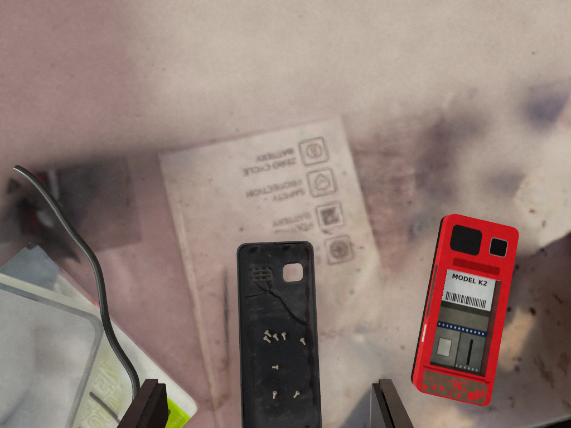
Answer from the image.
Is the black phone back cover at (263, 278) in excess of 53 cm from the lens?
No
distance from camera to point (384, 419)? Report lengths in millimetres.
120 mm
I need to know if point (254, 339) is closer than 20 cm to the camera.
No
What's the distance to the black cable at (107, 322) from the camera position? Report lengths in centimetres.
24.9 cm
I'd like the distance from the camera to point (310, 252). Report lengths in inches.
10.5 in
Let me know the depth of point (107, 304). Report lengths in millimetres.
253 mm
